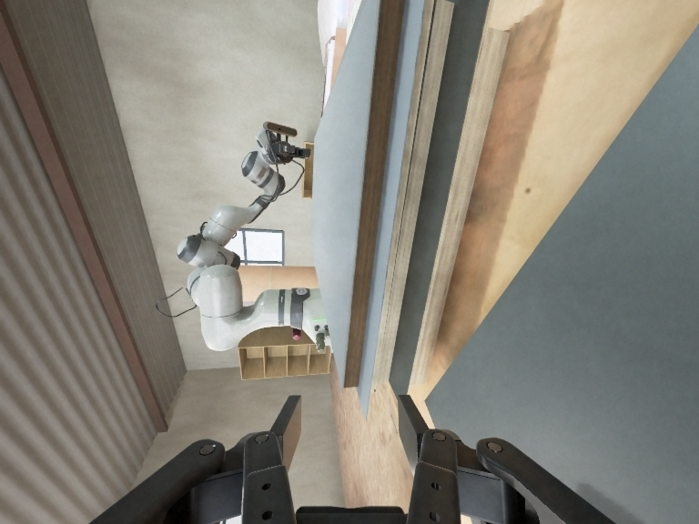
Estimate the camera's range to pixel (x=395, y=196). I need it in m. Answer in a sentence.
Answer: Along the camera's viewing axis, pixel (x=395, y=196) is 0.158 m out.
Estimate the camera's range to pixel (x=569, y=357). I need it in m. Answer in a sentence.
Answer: Along the camera's viewing axis, pixel (x=569, y=357) is 0.104 m out.
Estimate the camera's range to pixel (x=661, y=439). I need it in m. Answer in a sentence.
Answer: Along the camera's viewing axis, pixel (x=661, y=439) is 0.077 m out.
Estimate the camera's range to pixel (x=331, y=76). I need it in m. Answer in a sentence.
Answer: Along the camera's viewing axis, pixel (x=331, y=76) is 1.292 m out.
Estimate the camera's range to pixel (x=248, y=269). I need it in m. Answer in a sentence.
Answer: Along the camera's viewing axis, pixel (x=248, y=269) is 1.625 m out.
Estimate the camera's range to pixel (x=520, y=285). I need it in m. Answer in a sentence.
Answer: Along the camera's viewing axis, pixel (x=520, y=285) is 0.127 m out.
